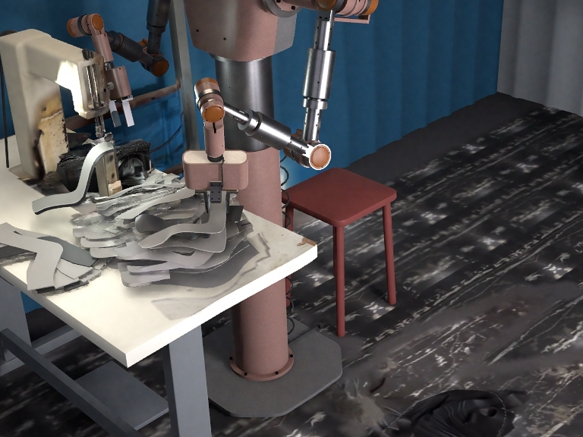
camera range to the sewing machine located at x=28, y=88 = 8 feet
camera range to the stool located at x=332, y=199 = 10 feet
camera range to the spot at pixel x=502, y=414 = 9 feet
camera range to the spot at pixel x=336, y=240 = 10 feet
